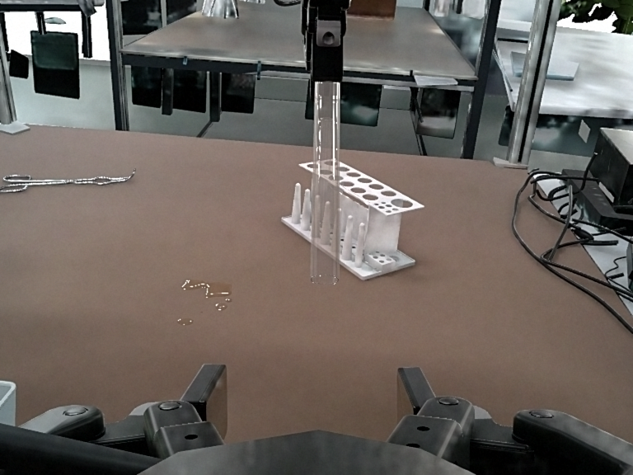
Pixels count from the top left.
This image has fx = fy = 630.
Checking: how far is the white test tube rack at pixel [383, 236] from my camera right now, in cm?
Estimated at 93.1 centimetres.
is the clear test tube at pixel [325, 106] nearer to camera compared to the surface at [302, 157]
Yes
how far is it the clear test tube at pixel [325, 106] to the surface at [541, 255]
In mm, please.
Roughly 652 millimetres.
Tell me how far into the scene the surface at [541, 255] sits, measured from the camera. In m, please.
I'd say 0.971 metres.
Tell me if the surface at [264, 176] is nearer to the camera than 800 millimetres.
No
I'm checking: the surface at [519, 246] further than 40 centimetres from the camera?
Yes
